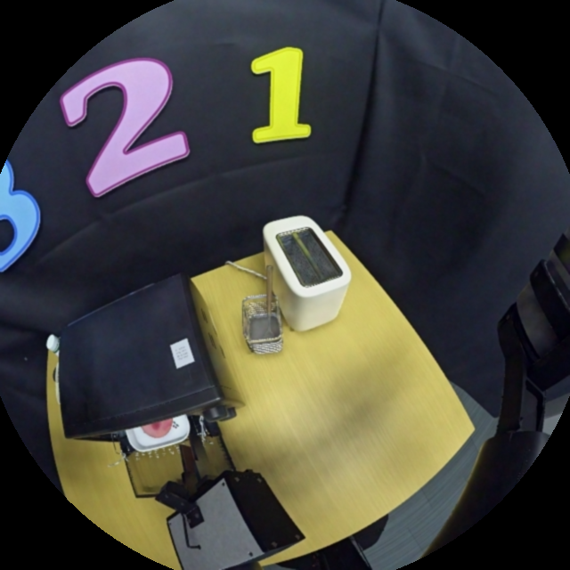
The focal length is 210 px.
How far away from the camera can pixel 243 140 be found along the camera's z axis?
47.5 centimetres

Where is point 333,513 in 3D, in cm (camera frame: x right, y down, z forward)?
(9.9, 46.5, 23.7)

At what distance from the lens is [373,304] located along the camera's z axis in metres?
0.536

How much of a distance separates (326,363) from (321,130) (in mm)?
712

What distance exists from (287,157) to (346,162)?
1.015 feet

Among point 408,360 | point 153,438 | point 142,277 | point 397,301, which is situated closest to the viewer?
point 153,438

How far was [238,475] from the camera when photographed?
0.414 ft

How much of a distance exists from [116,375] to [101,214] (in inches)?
16.83

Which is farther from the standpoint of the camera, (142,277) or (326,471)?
(142,277)

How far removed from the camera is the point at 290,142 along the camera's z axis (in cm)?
55.7

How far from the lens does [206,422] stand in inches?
13.09

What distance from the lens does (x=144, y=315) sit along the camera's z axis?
0.293 meters

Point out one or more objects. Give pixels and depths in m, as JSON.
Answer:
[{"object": "wire utensil basket", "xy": [257, 329], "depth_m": 0.486}, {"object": "white square dish", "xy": [135, 435], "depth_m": 0.264}, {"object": "white bread toaster", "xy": [320, 289], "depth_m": 0.365}]

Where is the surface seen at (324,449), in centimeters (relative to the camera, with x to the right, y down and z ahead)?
(8.0, 33.4, 33.2)

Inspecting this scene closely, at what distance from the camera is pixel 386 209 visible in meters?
0.845

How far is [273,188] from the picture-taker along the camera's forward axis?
67.4 centimetres

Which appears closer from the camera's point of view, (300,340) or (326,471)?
(326,471)

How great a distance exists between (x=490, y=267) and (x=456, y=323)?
367 mm
